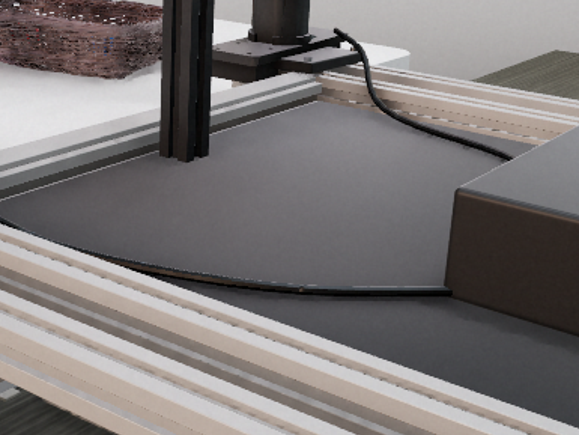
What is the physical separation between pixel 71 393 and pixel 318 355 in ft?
0.396

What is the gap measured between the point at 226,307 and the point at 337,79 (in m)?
0.580

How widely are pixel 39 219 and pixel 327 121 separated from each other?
14.87 inches

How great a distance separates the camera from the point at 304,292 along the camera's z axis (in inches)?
25.14

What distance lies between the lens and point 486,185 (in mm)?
639

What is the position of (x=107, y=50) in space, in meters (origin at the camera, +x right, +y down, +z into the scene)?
(-0.218, -0.200, 1.271)

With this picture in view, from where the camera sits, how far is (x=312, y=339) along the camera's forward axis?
53.5 cm

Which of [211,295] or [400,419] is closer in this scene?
[400,419]

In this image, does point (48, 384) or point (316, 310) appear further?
point (316, 310)

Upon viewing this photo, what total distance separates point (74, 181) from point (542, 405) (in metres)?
0.419

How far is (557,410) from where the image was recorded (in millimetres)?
537

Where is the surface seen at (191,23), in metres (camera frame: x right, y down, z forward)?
(-0.077, -0.153, 0.841)

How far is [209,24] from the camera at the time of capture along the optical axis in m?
0.861

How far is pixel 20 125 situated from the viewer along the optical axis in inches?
42.49

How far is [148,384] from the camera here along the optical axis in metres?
0.480

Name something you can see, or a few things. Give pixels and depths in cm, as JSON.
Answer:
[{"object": "dark brown wicker basket", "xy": [56, 53], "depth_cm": 130.4}, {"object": "black cable", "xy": [415, 291], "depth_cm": 64.7}]

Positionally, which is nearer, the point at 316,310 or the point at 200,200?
the point at 316,310

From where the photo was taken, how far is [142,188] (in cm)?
81.2
